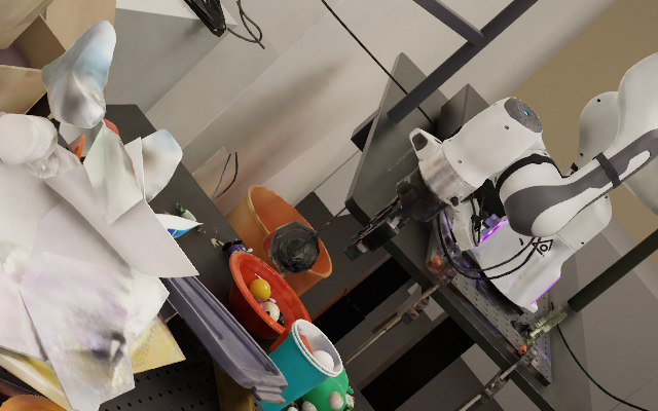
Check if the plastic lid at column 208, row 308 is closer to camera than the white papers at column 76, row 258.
No

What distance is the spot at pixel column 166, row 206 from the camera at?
About 7.9 ft

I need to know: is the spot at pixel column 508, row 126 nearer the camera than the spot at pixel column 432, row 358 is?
Yes

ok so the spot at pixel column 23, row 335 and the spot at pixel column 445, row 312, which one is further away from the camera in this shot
The spot at pixel column 445, row 312

